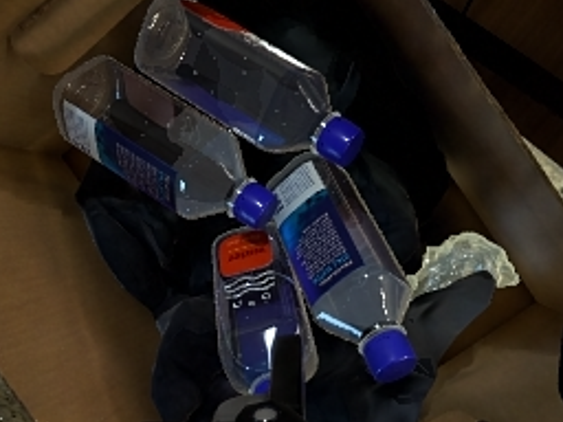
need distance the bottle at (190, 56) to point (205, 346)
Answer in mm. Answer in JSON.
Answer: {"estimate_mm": 216}
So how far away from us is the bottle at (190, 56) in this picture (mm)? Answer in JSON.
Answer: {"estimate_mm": 434}
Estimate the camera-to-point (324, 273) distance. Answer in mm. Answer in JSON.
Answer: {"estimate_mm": 392}
